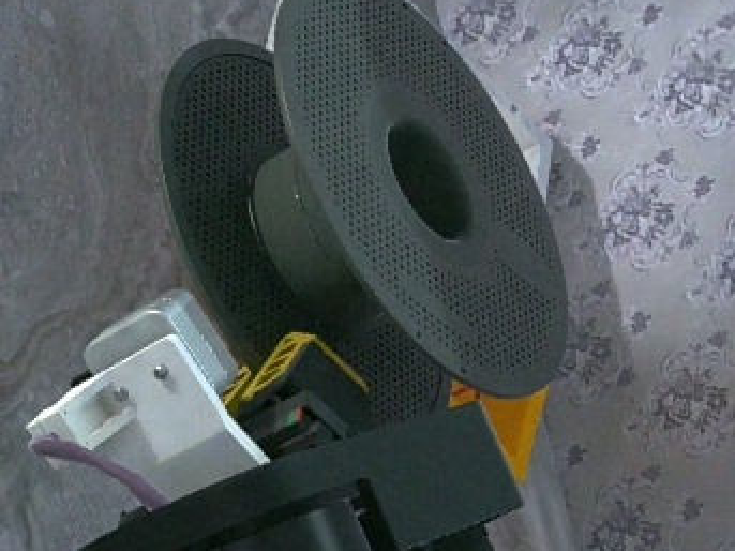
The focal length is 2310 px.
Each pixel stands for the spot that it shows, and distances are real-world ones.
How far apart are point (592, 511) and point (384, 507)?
0.835 metres

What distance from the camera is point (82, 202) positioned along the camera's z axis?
1.139 m

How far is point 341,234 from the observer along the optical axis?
0.884 metres

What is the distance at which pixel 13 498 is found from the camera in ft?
3.342

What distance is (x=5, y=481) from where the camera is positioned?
3.343 feet

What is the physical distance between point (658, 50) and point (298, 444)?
23.26 inches

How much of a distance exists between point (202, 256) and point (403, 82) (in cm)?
13.0

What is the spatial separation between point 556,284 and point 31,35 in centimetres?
31.4

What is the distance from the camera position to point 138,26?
4.051 feet

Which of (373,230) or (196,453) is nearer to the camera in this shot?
(196,453)

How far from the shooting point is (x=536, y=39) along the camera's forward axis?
1432 millimetres

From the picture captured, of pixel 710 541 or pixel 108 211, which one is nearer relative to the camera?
pixel 108 211

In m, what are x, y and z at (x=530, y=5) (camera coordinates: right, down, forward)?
(0.101, -0.168, 1.439)

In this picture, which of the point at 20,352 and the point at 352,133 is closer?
the point at 352,133

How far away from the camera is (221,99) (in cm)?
98.9

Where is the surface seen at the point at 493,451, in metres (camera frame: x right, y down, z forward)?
(0.031, 0.044, 0.572)

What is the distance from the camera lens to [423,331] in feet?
2.966
